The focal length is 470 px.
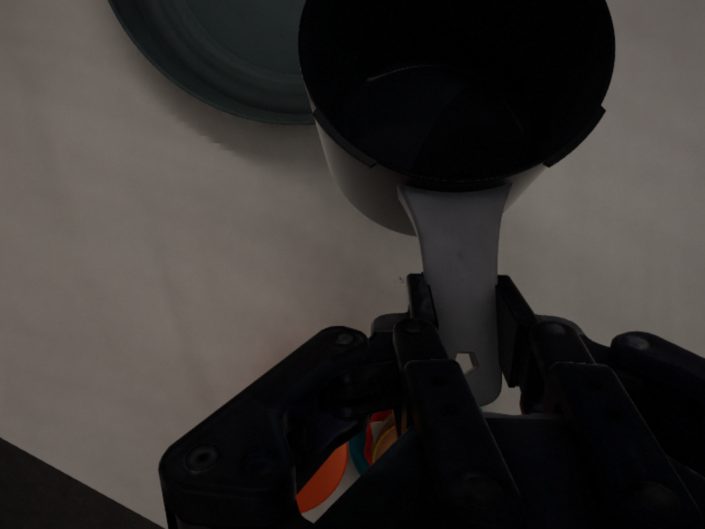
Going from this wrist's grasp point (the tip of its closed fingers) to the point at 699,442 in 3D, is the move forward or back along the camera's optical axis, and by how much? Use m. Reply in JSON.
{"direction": "back", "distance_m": 0.067}

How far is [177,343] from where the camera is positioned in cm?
34.4

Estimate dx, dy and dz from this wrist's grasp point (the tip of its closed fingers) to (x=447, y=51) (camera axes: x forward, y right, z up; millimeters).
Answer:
(84, 14, 126)

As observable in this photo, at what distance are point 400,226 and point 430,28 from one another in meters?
0.107

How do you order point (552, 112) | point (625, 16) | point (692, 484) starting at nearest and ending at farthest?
point (692, 484), point (552, 112), point (625, 16)

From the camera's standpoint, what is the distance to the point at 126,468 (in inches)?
13.92

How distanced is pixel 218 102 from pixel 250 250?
10.1cm

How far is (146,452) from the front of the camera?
35.2cm

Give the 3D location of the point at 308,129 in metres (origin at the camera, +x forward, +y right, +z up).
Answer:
(0.330, -0.030, 0.094)

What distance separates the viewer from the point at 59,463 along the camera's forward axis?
35.4 cm

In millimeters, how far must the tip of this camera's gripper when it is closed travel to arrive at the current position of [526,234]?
188

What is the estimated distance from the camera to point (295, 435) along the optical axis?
10.6cm

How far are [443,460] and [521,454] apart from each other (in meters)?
0.019

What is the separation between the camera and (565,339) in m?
0.118

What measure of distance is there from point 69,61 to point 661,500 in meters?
0.395

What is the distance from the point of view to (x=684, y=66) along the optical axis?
0.322m

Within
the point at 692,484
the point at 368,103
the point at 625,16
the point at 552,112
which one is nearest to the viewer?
the point at 692,484

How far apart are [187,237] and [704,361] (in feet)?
1.003

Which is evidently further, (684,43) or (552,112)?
(684,43)

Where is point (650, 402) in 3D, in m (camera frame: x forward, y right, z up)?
(0.123, 0.077, -0.036)

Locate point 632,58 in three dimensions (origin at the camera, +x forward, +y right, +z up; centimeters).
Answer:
(32.2, 19.1, 14.0)

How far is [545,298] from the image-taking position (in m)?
0.337

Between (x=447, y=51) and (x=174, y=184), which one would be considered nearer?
(x=447, y=51)

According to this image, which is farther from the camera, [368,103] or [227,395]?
[227,395]

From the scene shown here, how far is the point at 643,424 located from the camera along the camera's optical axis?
83 millimetres

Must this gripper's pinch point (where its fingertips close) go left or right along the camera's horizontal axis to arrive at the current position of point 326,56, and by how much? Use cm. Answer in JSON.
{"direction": "left", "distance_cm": 4.8}

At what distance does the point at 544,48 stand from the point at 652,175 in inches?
6.75
